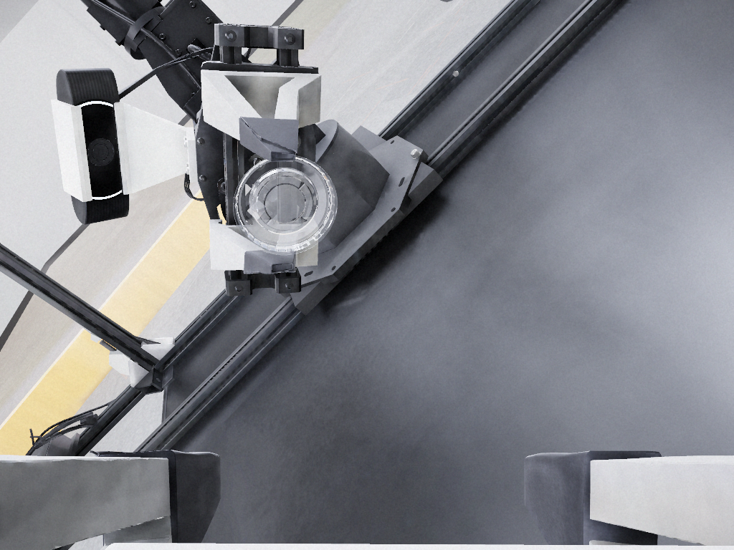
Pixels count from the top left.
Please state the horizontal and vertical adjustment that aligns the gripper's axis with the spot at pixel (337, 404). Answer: 0.025 metres left and 0.081 metres down
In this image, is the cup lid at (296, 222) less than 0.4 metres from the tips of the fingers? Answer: Yes
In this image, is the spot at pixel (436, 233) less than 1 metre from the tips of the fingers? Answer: Yes
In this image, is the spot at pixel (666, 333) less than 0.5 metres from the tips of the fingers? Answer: Yes
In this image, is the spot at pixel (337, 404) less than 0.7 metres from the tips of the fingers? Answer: Yes
